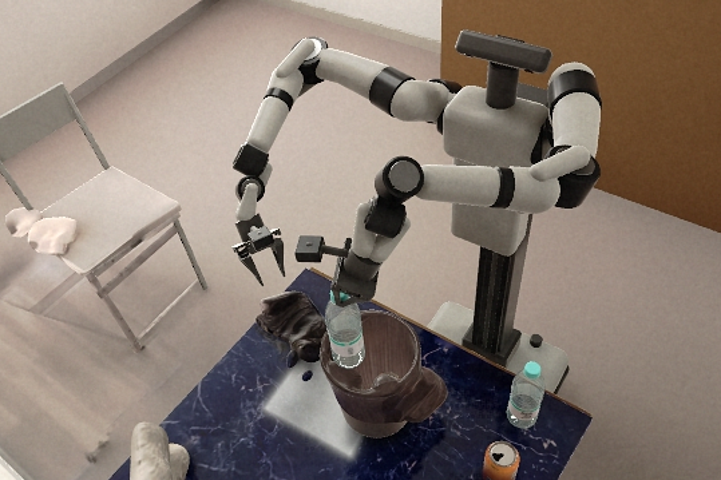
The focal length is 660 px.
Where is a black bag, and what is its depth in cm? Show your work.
Position in the image: (301, 332)
Endpoints: (279, 338), (318, 310)
Apparent span = sqrt((318 - 279)**2 + (338 - 310)**2) = 48 px
Actual span ~ 12.5 cm
Distance from the camera = focal length * actual span / apparent span = 660 * 12.5 / 48 = 171.9 cm
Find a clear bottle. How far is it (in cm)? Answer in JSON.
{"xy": [526, 391], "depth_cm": 131.9}
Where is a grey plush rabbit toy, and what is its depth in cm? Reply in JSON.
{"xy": [159, 473], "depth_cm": 131.8}
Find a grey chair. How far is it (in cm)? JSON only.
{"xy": [106, 219], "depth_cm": 242.5}
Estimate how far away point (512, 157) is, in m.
1.310
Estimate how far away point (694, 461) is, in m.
2.103
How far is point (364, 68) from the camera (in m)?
1.365
